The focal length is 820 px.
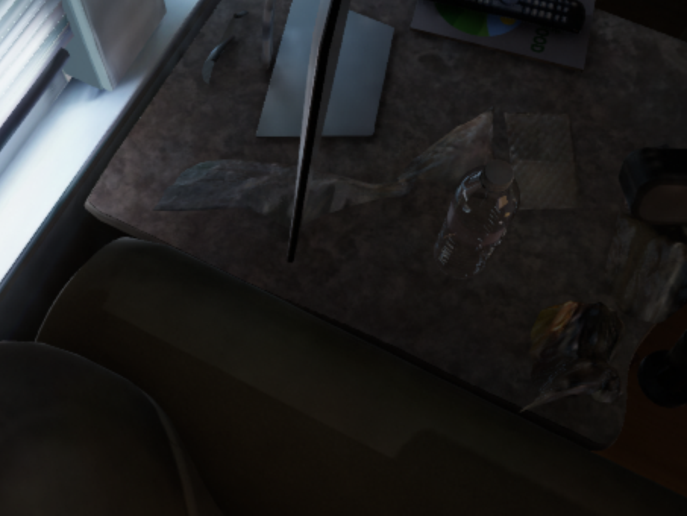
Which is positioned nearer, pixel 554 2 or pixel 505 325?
pixel 505 325

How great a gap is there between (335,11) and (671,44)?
28.74 inches

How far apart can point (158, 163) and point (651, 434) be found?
0.982m

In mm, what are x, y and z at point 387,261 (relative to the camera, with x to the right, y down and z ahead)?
(50, 4, 953)

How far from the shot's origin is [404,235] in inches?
38.07

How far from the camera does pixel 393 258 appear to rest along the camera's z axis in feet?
3.133

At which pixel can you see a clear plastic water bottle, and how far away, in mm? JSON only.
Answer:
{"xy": [483, 223], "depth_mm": 806}

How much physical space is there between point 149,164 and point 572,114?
20.84 inches

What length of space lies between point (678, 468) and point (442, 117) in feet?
2.629

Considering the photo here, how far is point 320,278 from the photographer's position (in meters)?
0.940

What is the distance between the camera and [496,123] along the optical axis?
1.035 metres

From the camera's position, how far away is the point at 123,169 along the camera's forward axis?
98.0cm

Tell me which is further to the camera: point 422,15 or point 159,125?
point 422,15

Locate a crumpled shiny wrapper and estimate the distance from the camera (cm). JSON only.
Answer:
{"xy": [569, 336], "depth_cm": 89.1}

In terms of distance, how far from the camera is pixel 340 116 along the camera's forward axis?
3.349 feet

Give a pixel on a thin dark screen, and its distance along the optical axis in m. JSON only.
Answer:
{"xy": [341, 72], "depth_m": 1.047}

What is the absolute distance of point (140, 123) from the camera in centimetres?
100.6

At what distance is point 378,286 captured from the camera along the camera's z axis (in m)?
0.940

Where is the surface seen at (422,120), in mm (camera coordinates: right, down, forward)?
(98, -171, 1031)

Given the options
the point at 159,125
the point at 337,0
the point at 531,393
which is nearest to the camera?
the point at 337,0

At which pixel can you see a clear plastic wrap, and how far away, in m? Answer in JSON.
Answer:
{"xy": [276, 191], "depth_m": 0.938}
